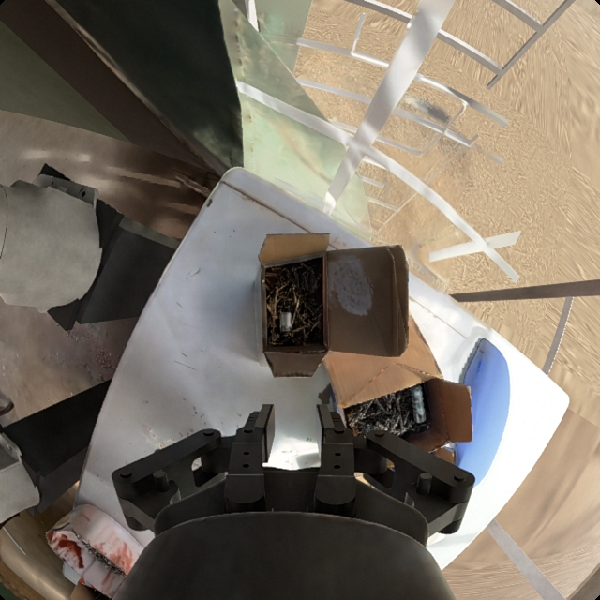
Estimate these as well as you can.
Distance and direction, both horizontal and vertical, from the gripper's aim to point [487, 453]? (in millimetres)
259 right and 136 down
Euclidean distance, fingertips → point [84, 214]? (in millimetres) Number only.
325
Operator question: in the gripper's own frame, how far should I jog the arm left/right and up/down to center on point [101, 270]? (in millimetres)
246 left and 110 up
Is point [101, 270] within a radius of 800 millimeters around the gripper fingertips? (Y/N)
Y.
